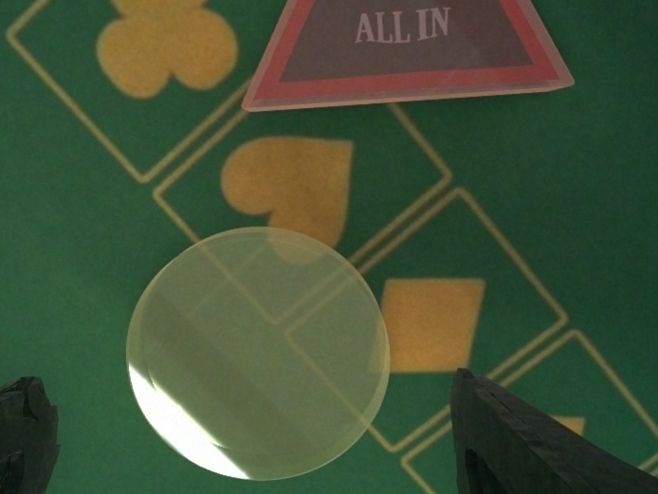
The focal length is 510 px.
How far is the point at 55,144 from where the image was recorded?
0.11 meters

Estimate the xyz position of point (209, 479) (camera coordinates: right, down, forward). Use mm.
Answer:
(-31, 60, 131)

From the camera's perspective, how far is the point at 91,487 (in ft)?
0.43

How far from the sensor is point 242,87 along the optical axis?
0.11 metres

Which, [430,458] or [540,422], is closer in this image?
[540,422]

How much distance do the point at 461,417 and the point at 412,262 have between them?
4.0 centimetres

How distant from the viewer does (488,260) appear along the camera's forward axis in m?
0.12

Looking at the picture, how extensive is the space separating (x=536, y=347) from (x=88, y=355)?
0.361 ft

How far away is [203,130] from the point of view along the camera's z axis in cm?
11.4

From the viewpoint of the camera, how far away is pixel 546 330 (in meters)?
0.12

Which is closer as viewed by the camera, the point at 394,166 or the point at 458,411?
the point at 458,411

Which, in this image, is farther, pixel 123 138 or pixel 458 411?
pixel 123 138

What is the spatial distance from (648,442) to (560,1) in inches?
4.30

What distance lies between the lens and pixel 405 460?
13.0 cm

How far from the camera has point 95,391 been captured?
126mm

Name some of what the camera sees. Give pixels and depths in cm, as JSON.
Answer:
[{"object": "clear round disc", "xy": [275, 359], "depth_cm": 11.4}]

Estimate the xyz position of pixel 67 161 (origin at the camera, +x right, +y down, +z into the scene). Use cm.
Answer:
(-6.0, -2.0, 11.5)

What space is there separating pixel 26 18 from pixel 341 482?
0.434 feet
